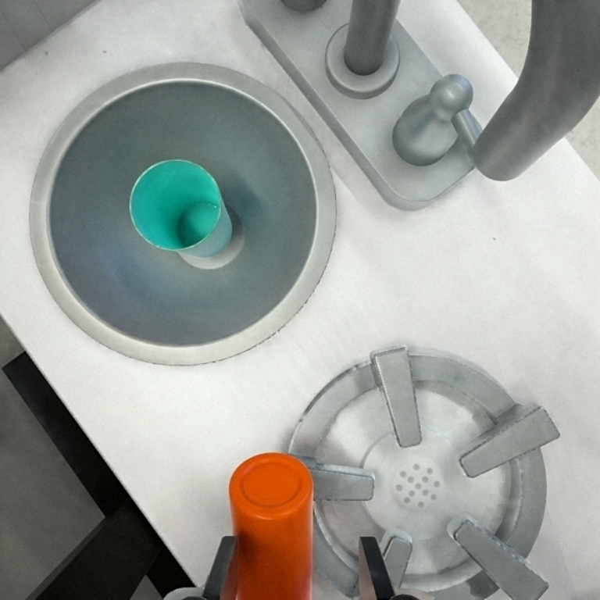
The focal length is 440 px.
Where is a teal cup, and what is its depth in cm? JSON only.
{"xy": [195, 223], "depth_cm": 29.9}
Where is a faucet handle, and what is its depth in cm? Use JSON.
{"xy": [423, 123], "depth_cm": 19.5}
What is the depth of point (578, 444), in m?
0.234
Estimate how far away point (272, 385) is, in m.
0.237
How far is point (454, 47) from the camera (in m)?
0.243
